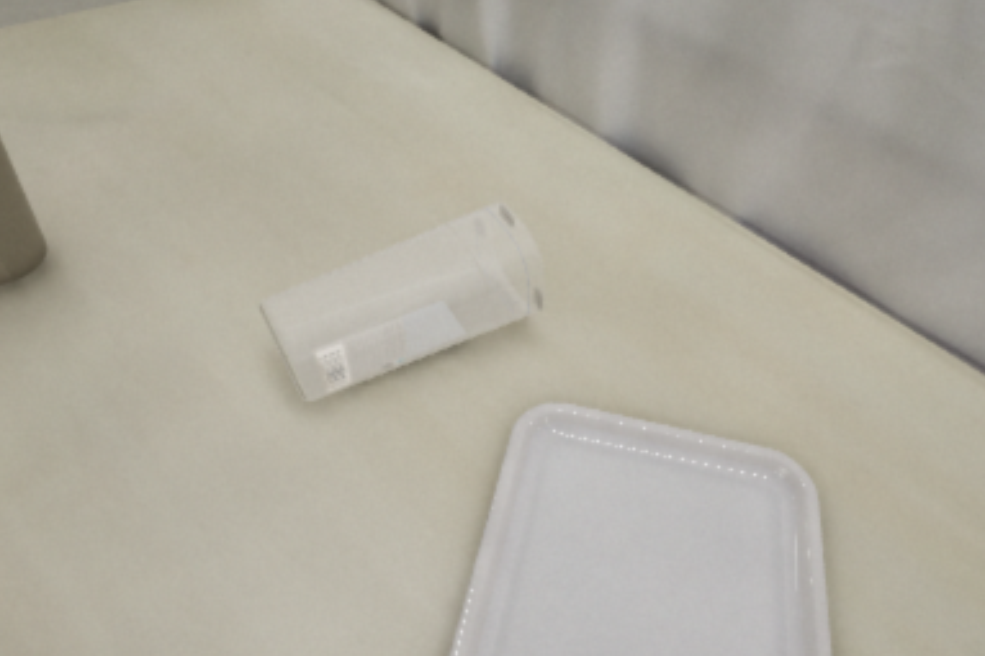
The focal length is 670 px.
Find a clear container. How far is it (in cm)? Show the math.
Pixel: (379, 317)
Edges: (280, 355), (537, 248)
Span in the image = sqrt((537 - 280)^2 + (355 - 248)^2) = 278 px
True span ≈ 16.7 cm
Distance = focal length * true span / span in the image = 670 * 16.7 / 278 = 40.2 cm
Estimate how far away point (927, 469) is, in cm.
45.4
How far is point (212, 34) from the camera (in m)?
0.711
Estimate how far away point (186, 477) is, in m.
0.386
